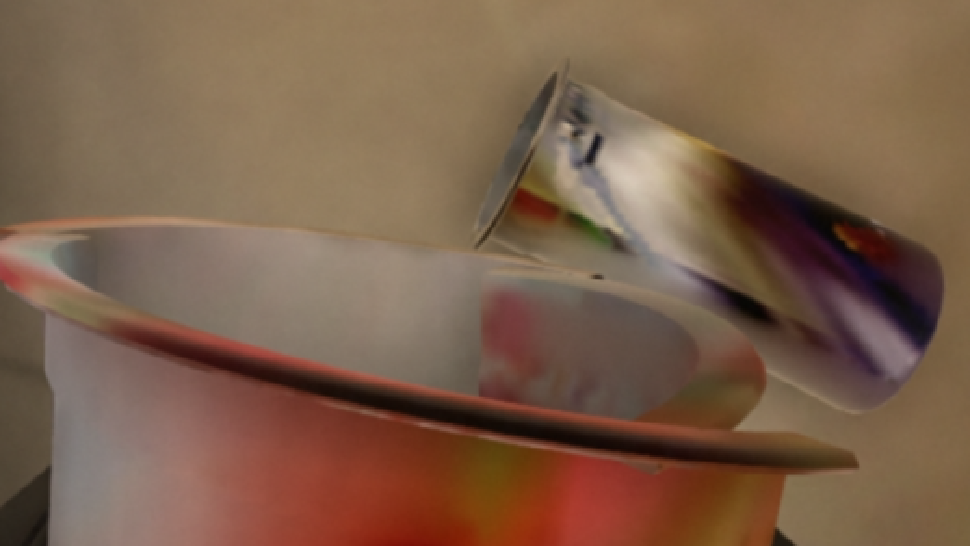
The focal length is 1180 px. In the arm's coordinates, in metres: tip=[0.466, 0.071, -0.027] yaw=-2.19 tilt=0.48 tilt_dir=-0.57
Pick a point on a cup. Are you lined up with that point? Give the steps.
Cup: pixel (850, 272)
Where the gripper would land: (368, 500)
Gap right in the image: about 0.086 m
Gap up in the image: about 0.009 m
Image right, in the arm's axes = (cos(yaw), sin(yaw)) = (cos(-2.19), sin(-2.19)) = (-0.580, -0.814)
Image up, in the arm's axes = (-sin(yaw), cos(yaw)) = (0.814, -0.580)
Move = gap right * image right + gap up * image up = 0.086 * (-0.580, -0.814) + 0.009 * (0.814, -0.580) = (-0.043, -0.075) m
Target = tip + move = (0.466, 0.071) + (-0.043, -0.075) = (0.423, -0.004) m
Length of the move = sqrt((-0.043)^2 + (-0.075)^2) = 0.086 m
Lined up (within 0.02 m)? 0.086 >= 0.02, so no
